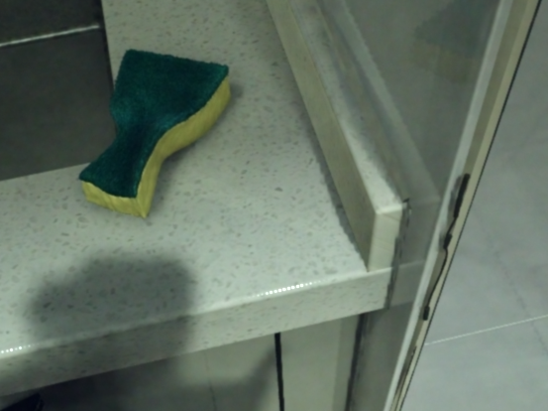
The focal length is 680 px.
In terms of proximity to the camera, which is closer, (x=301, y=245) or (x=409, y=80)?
(x=409, y=80)

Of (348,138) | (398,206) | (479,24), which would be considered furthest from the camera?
(348,138)

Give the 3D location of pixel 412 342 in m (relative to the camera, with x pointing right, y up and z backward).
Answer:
(0.066, -0.065, -0.324)

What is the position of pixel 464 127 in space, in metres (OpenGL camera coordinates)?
(0.057, 0.023, -0.205)

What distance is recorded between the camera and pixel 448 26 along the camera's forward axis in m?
0.201

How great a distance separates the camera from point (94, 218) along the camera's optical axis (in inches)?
12.88

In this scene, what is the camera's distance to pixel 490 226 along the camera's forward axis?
9.80 inches

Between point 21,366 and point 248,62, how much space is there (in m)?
0.203

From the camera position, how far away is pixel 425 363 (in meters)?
0.345

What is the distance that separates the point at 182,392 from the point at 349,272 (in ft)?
0.531

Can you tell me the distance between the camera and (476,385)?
39.2cm

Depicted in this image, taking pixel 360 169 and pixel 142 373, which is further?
pixel 142 373

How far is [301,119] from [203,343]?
12.7 cm

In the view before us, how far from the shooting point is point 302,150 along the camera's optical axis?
1.143 ft

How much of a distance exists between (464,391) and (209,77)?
0.229 m

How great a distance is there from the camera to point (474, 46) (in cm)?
18.7

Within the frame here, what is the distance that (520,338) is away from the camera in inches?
13.66
